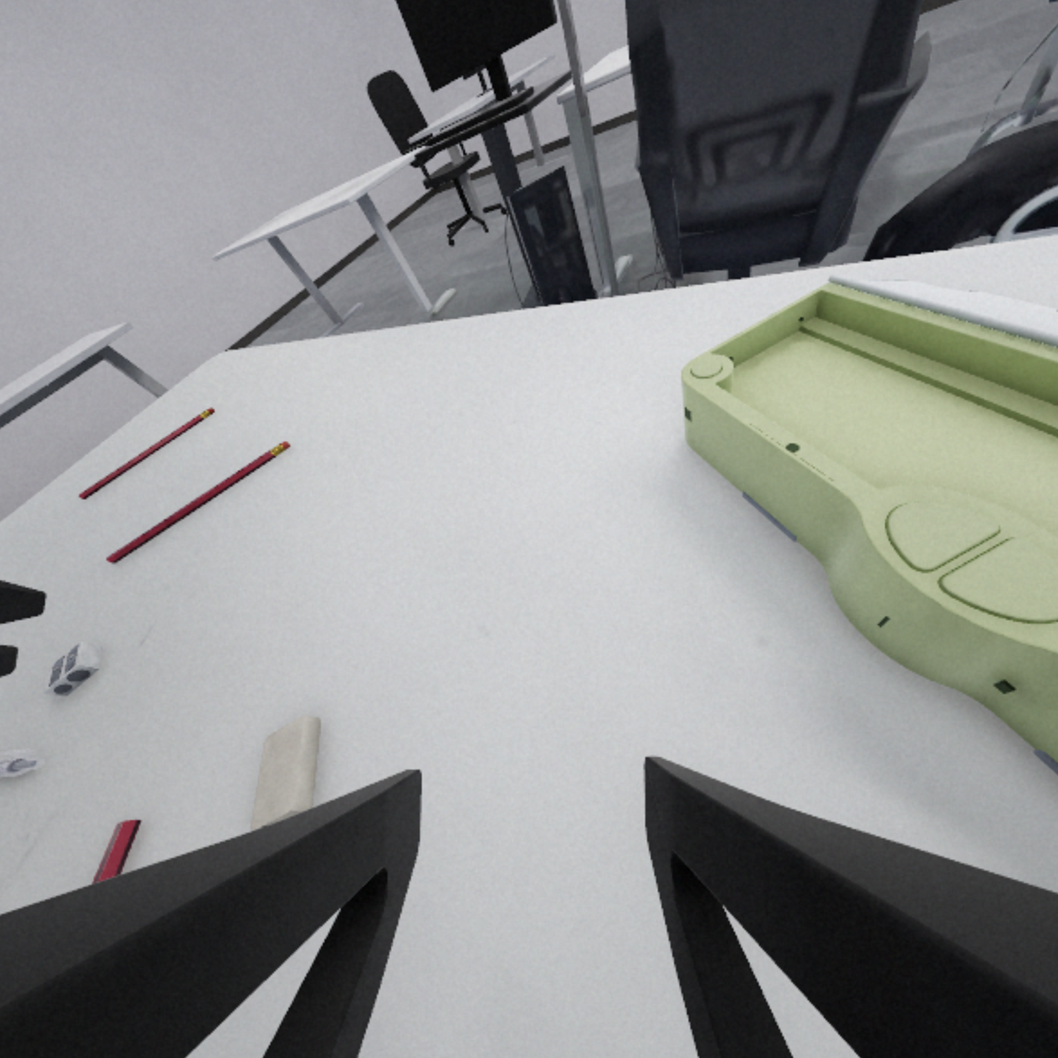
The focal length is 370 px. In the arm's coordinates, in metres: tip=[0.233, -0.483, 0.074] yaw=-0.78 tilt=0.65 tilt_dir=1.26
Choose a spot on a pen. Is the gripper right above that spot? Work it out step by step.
Pen: at (2, 763)
Spot straight below the gripper: (614, 796)
Gap right in the picture ≈ -0.373 m
Gap up in the picture ≈ 0.015 m
Picture right, in the arm's axes = (cos(yaw), sin(yaw)) = (cos(-0.78), sin(-0.78)) = (0.711, -0.703)
Picture up, in the arm's axes = (-sin(yaw), cos(yaw)) = (0.703, 0.711)
Move = gap right × picture right + gap up × picture up = -0.373 × (0.711, -0.703) + 0.015 × (0.703, 0.711) = (-0.255, 0.273) m
New position = tip + move = (0.233, -0.483) + (-0.255, 0.273) = (-0.022, -0.210) m
Distance to move = √((-0.255)² + 0.273²) = 0.374 m
Lined up (within 0.02 m)? 0.374 ≥ 0.02, so no
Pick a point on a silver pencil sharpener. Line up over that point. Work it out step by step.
Silver pencil sharpener: at (74, 664)
Spot straight below the gripper: (614, 796)
Gap right in the picture ≈ -0.370 m
Gap up in the picture ≈ 0.071 m
Picture right, in the arm's axes = (cos(yaw), sin(yaw)) = (cos(-0.78), sin(-0.78)) = (0.711, -0.703)
Picture up, in the arm's axes = (-sin(yaw), cos(yaw)) = (0.703, 0.711)
Move = gap right × picture right + gap up × picture up = -0.370 × (0.711, -0.703) + 0.071 × (0.703, 0.711) = (-0.213, 0.311) m
New position = tip + move = (0.233, -0.483) + (-0.213, 0.311) = (0.020, -0.172) m
Distance to move = √((-0.213)² + 0.311²) = 0.377 m
Lined up already (within 0.02 m)? 0.377 ≥ 0.02, so no
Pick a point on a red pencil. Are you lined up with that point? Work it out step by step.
Red pencil: at (246, 469)
Spot straight below the gripper: (614, 796)
Gap right in the picture ≈ -0.339 m
Gap up in the picture ≈ 0.254 m
Picture right, in the arm's axes = (cos(yaw), sin(yaw)) = (cos(-0.78), sin(-0.78)) = (0.711, -0.703)
Picture up, in the arm's axes = (-sin(yaw), cos(yaw)) = (0.703, 0.711)
Move = gap right × picture right + gap up × picture up = -0.339 × (0.711, -0.703) + 0.254 × (0.703, 0.711) = (-0.062, 0.419) m
New position = tip + move = (0.233, -0.483) + (-0.062, 0.419) = (0.171, -0.064) m
Distance to move = √((-0.062)² + 0.419²) = 0.424 m
Lined up (within 0.02 m)? 0.424 ≥ 0.02, so no
